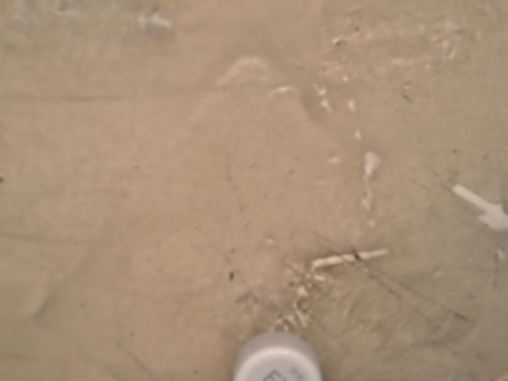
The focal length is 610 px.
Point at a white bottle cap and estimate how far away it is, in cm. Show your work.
Pixel: (280, 377)
Opposite edges: (233, 380), (321, 380)
Apparent size = 321 − 233 = 88 px
Real size ≈ 3.0 cm
Distance from the camera = focal length × real size ÷ apparent size = 610 × 3.0 ÷ 88 = 20.8 cm
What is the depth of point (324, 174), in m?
0.202
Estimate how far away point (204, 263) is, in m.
0.210
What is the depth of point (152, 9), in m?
0.192
